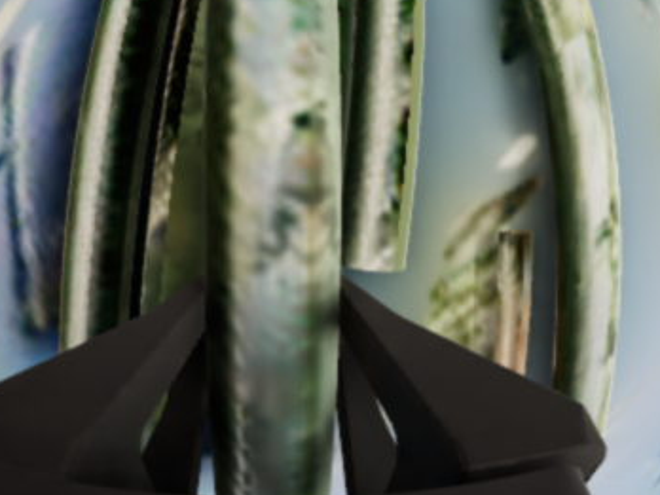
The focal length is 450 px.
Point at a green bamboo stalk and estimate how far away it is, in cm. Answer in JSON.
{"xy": [285, 118], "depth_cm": 8.5}
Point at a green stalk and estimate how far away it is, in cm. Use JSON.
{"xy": [577, 274], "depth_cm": 14.6}
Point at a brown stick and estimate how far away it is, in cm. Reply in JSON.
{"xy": [513, 338], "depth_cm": 15.5}
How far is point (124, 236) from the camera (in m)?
0.146
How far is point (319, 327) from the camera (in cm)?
9.1
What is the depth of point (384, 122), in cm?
13.7
